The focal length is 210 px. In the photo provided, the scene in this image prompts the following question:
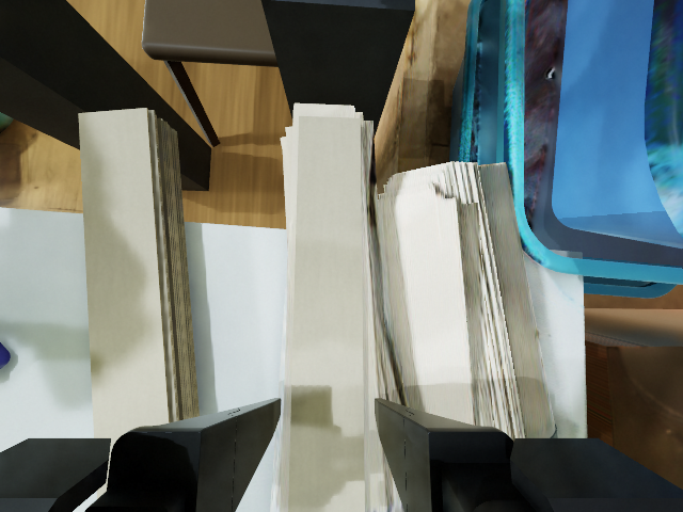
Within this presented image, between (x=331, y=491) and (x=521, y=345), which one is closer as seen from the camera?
(x=331, y=491)

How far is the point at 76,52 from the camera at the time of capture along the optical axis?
315mm

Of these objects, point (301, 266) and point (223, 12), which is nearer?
point (301, 266)

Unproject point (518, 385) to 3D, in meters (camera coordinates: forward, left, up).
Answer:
(0.165, -0.138, -0.101)

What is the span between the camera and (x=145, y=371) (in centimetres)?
13.6

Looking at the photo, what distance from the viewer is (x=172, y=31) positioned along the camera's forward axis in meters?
0.398

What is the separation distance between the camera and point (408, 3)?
0.638 ft

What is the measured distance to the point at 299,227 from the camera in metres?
0.146

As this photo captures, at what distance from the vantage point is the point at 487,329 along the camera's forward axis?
0.523ft

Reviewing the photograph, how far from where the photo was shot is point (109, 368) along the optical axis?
0.136 meters

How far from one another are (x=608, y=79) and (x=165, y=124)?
30.0 centimetres

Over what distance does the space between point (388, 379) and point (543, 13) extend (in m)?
0.337

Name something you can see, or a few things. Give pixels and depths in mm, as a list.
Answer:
- long beige strip (338,291): 141 mm

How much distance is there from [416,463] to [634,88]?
210mm

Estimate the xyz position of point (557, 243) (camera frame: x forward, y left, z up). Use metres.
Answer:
(0.196, -0.201, 0.011)

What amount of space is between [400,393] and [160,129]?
0.850 feet

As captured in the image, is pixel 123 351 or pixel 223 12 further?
pixel 223 12

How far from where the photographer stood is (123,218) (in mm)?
142
